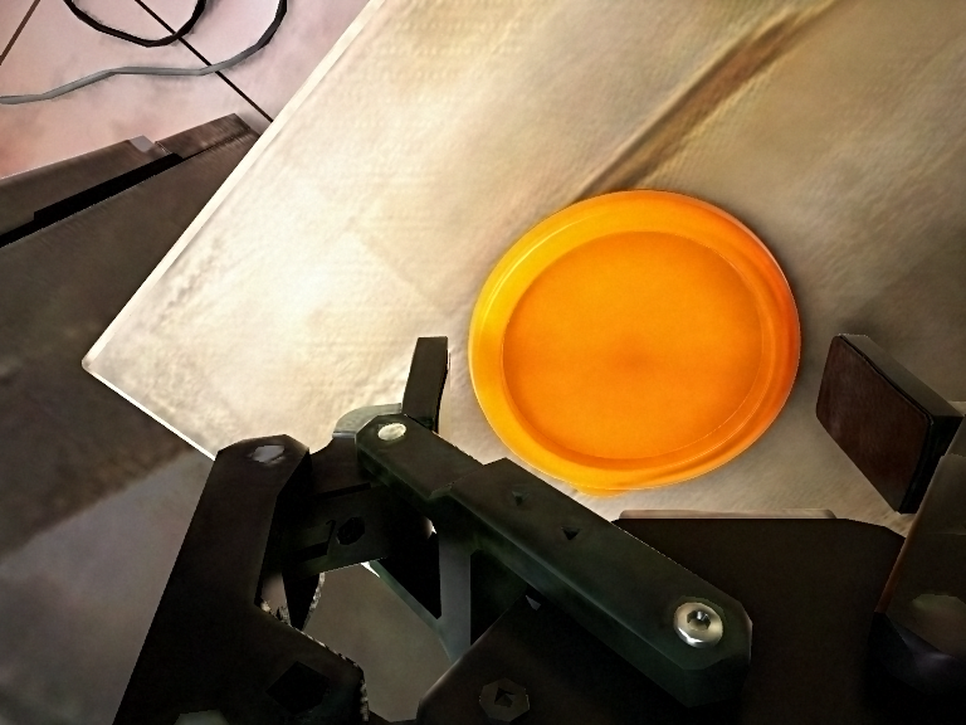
Prompt: How far are the gripper fingertips from the spot at pixel x=11, y=648? Measure in m.
Response: 0.319

Prompt: How far are the gripper fingertips from the spot at pixel x=125, y=494? Measure in m.
Response: 0.365

Prompt: How far are the gripper fingertips from the spot at pixel x=106, y=686? Measure in m.
Response: 0.316

